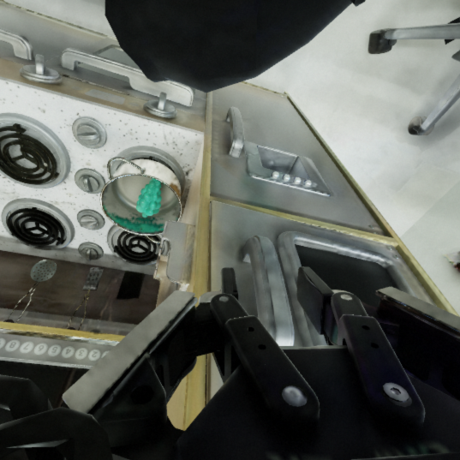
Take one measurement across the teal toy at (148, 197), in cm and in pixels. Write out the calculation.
True size: about 3.9 cm
Opposite edges: (139, 194), (160, 201)
Size in pixels = sqrt((160 - 139)^2 + (201 - 194)^2) = 22 px
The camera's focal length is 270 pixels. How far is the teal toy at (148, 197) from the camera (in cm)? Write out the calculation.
Depth = focal length * true size / size in pixels = 270 * 3.9 / 22 = 47.9 cm
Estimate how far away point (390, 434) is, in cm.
6.2
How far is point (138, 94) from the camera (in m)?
0.512
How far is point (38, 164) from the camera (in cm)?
45.5
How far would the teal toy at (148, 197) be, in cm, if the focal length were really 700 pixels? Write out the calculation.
Depth = focal length * true size / size in pixels = 700 * 3.9 / 22 = 124.1 cm
